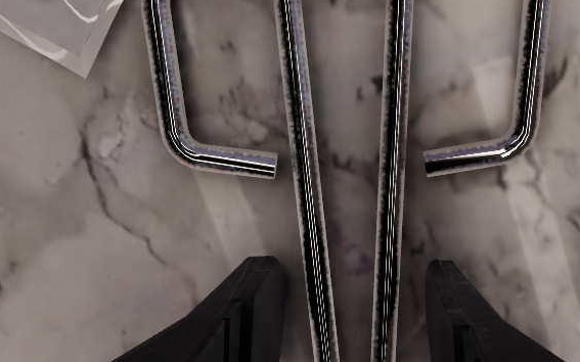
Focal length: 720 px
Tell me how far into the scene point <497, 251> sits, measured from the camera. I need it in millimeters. ~150 millimeters
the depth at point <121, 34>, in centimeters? ~14.7 centimeters
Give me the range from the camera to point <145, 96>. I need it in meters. ~0.150 meters
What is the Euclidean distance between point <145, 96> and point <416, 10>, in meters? ~0.057 meters
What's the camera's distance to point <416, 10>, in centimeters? ~13.8 centimeters
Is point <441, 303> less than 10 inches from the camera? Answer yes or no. yes
